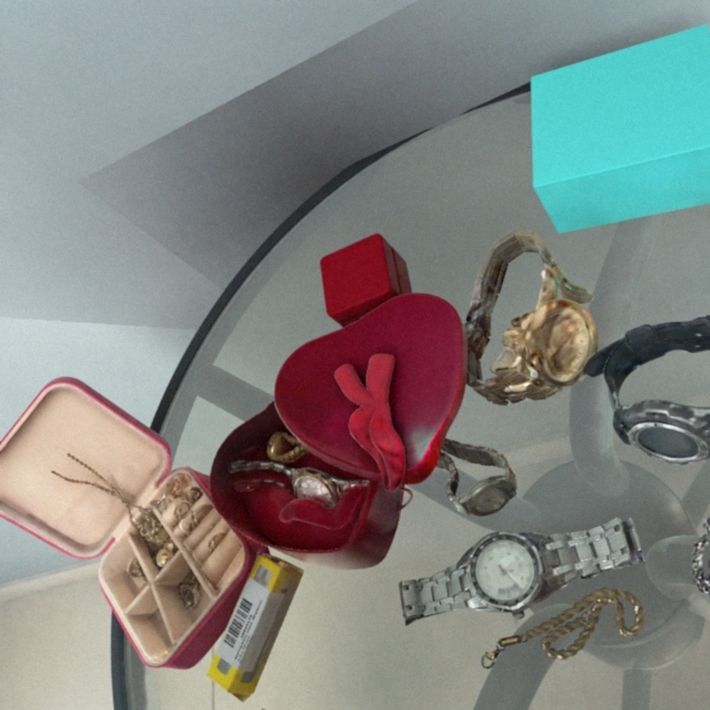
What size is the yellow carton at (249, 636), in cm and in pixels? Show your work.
True size ≈ 8.8 cm
Edges: (226, 691), (283, 559)
Apparent size = √((283 - 226)² + (691 - 559)²) = 144 px
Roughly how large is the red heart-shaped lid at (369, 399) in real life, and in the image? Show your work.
True size ≈ 13.0 cm
Edges: (326, 462), (441, 298)
Apparent size = √((441 - 326)² + (462 - 298)²) = 200 px
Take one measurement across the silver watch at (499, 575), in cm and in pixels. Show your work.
True size ≈ 14.4 cm
Edges: (398, 587), (645, 559)
Apparent size = √((645 - 398)² + (587 - 559)²) = 249 px
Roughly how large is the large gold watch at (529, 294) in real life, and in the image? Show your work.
True size ≈ 11.4 cm
Edges: (527, 230), (533, 401)
Apparent size = √((533 - 527)² + (401 - 230)²) = 171 px
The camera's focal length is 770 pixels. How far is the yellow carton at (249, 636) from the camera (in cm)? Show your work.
Distance = focal length × true size / apparent size = 770 × 8.8 / 144 = 47.1 cm
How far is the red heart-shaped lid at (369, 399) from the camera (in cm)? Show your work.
Distance = focal length × true size / apparent size = 770 × 13.0 / 200 = 50.0 cm
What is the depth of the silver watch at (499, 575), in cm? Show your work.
Distance = focal length × true size / apparent size = 770 × 14.4 / 249 = 44.5 cm
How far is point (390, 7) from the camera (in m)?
0.517
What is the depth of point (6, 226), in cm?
67.5
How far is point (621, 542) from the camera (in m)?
0.416
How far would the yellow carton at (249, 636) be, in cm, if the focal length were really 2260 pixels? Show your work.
Distance = focal length × true size / apparent size = 2260 × 8.8 / 144 = 138.1 cm
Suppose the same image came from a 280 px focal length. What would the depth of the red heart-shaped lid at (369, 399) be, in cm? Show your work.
Distance = focal length × true size / apparent size = 280 × 13.0 / 200 = 18.2 cm
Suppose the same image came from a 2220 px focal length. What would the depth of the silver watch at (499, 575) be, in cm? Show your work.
Distance = focal length × true size / apparent size = 2220 × 14.4 / 249 = 128.4 cm
